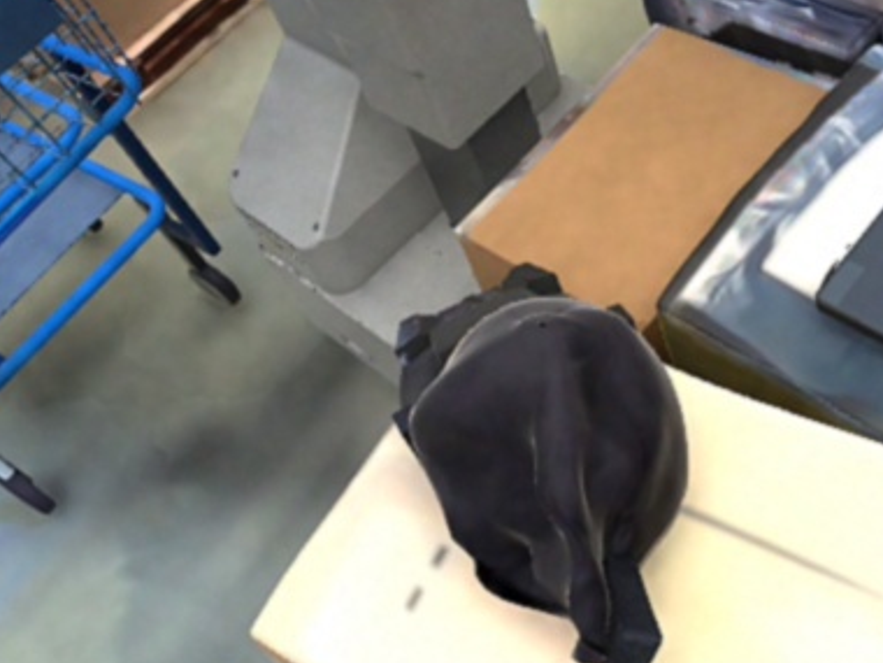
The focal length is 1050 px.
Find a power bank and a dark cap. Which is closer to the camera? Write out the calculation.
Power bank: at (863, 296), depth ≈ 73.7 cm
Dark cap: at (575, 454), depth ≈ 54.6 cm
Depths: 54.6 < 73.7
Answer: dark cap
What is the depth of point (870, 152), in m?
0.841
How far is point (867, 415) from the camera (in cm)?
71.8
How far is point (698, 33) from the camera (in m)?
1.060
